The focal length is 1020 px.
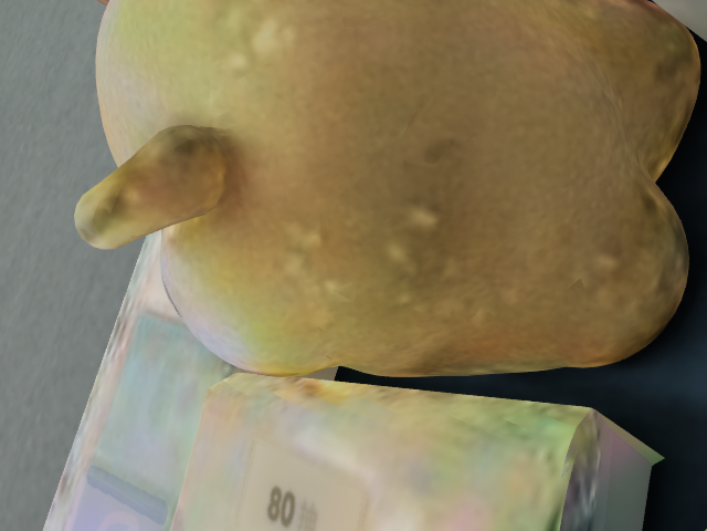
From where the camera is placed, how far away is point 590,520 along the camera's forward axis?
20.9cm

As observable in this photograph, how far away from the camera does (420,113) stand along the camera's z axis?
0.709ft

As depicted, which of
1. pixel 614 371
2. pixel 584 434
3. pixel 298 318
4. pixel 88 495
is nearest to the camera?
pixel 584 434

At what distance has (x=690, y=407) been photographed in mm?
241

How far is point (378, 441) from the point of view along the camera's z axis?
0.778 feet

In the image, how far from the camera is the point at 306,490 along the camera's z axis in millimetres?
247

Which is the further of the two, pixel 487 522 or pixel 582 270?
pixel 582 270

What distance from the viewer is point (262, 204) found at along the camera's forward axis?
0.738ft

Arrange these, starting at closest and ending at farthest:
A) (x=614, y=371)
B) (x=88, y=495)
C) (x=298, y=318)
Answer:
(x=298, y=318) < (x=614, y=371) < (x=88, y=495)

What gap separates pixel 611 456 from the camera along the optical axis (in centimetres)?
22.3

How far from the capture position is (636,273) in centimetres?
23.1

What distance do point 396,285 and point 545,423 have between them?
4.4 cm

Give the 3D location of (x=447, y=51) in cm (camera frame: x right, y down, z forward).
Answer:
(2.0, -4.5, 21.6)

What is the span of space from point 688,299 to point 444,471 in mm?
78

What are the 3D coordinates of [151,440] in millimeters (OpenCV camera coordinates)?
(-63, 55, 317)

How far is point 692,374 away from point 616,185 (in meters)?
0.05

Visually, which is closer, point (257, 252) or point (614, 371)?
point (257, 252)

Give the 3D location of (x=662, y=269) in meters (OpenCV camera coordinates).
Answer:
(0.070, 0.001, 0.234)

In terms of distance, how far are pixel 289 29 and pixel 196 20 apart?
0.065 ft

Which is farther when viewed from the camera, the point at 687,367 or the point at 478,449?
the point at 687,367

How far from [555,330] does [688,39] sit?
80 millimetres

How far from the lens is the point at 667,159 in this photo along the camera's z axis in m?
0.26

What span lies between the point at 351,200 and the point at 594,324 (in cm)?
6.3
